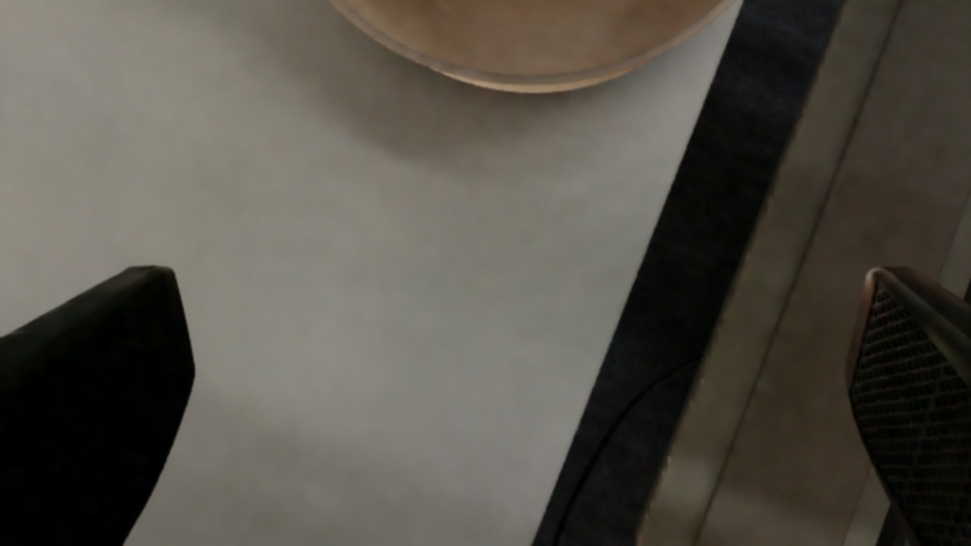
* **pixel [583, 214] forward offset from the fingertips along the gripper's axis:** 0.15 m
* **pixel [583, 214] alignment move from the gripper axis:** Right: 0.02 m and down: 0.06 m
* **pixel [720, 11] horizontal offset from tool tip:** Right: 0.05 m
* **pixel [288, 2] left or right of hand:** Left
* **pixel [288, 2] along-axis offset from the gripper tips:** 0.20 m
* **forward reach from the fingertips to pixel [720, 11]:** 0.12 m
